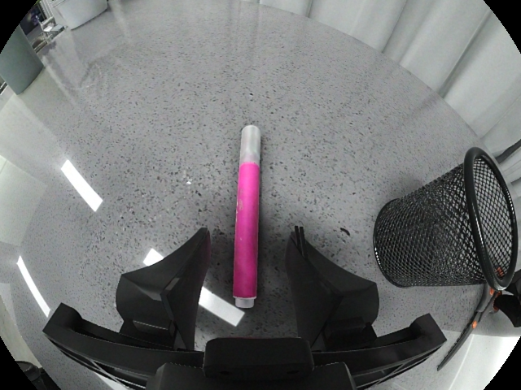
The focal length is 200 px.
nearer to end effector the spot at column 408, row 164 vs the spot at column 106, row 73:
spot at column 408, row 164
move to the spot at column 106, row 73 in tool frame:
20.0 cm to the left, 15.8 cm up and 14.5 cm forward
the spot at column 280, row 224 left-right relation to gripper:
right
